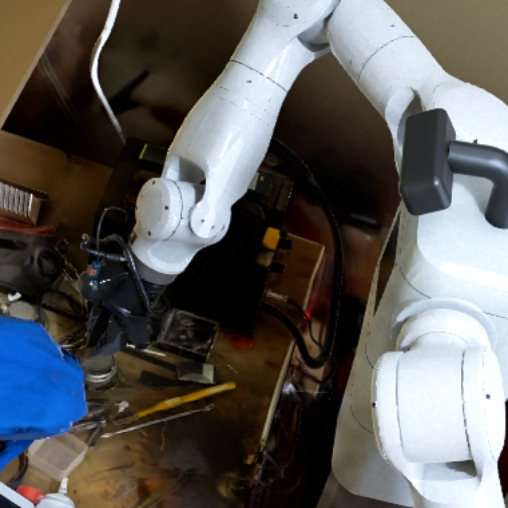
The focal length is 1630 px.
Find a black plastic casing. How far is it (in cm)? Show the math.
Position in the image: (28, 266)
Edge pixels: (7, 287), (27, 232)
Size in the image = √((27 - 7)² + (287 - 232)²) = 59 px
Actual size ≈ 8.2 cm
Depth = focal length × actual size / size in the image = 1630 × 8.2 / 59 = 226.5 cm
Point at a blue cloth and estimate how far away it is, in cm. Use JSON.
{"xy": [3, 397], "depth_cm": 202.5}
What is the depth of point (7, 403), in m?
2.02
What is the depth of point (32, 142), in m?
2.50
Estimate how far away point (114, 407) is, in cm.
219.3
